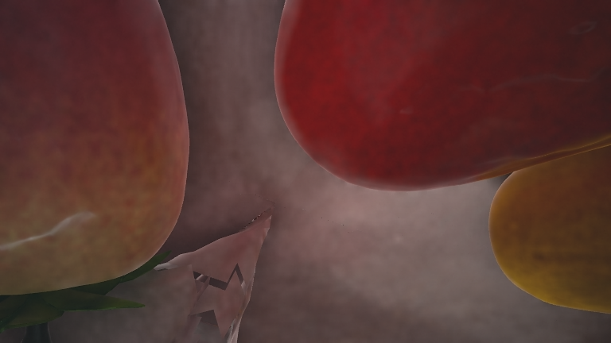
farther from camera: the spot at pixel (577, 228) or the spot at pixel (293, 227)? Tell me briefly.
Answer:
The spot at pixel (293, 227), by depth.
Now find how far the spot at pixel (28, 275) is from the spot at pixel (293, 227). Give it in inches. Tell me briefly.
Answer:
2 inches
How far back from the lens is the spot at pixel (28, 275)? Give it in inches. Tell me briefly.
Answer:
It's about 3 inches away.
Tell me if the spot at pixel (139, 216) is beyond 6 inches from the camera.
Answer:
no
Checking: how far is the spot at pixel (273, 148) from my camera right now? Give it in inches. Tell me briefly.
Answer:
It's about 4 inches away.
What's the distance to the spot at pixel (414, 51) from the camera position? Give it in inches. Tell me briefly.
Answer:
2 inches.
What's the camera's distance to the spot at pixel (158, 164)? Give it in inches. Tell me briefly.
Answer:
The depth is 3 inches.
